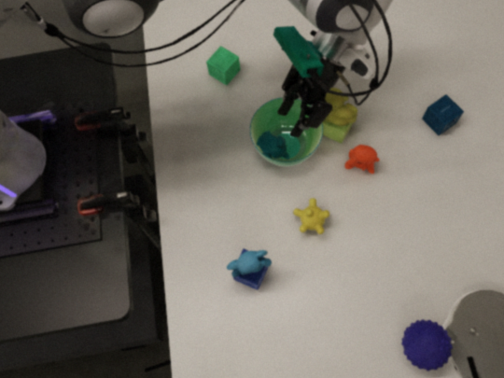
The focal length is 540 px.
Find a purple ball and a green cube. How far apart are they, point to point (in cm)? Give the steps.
Purple ball: pixel (427, 348), depth ≈ 92.4 cm
Green cube: pixel (219, 62), depth ≈ 121.2 cm
Gap in the image plane ≈ 66.4 cm
Depth gap = 121.2 − 92.4 = 28.8 cm
Total distance = √(gap in the image plane² + depth gap²) = √(66.4² + 28.8²) = 72.4 cm
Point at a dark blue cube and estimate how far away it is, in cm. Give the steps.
Position in the image: (442, 119)
Edge pixels: (430, 126), (454, 102)
Apparent size = √((454 − 430)² + (126 − 102)²) = 34 px
Physical size ≈ 7.2 cm
Distance = focal length × physical size ÷ apparent size = 540 × 7.2 ÷ 34 = 114.4 cm
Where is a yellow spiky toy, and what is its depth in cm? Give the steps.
Position in the image: (307, 216)
Edge pixels: (299, 227), (325, 210)
Apparent size = √((325 − 299)² + (227 − 210)²) = 31 px
Physical size ≈ 6.2 cm
Distance = focal length × physical size ÷ apparent size = 540 × 6.2 ÷ 31 = 108.0 cm
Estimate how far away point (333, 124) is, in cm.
113.8
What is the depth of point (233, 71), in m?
1.239
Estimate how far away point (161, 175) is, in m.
1.164
